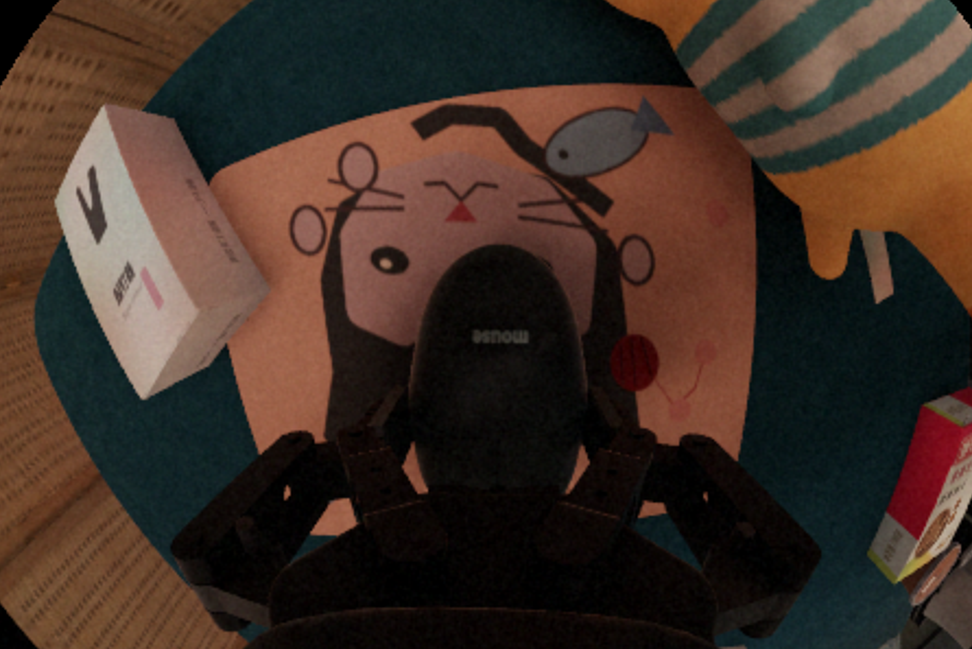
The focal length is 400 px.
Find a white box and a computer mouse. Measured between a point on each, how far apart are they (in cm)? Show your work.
White box: pixel (123, 241), depth ~ 10.2 cm
Computer mouse: pixel (483, 317), depth ~ 12.2 cm
Offset across the image ~ 15.2 cm
Depth offset = 12.2 - 10.2 = 2.0 cm
Straight-line distance = sqrt(offset across the image**2 + depth offset**2) = sqrt(15.2**2 + 2.0**2) = 15.3 cm
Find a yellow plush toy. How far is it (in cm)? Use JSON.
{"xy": [787, 44], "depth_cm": 5.1}
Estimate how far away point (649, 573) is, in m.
0.062
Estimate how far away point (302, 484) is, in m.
0.103
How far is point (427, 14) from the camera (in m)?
0.125
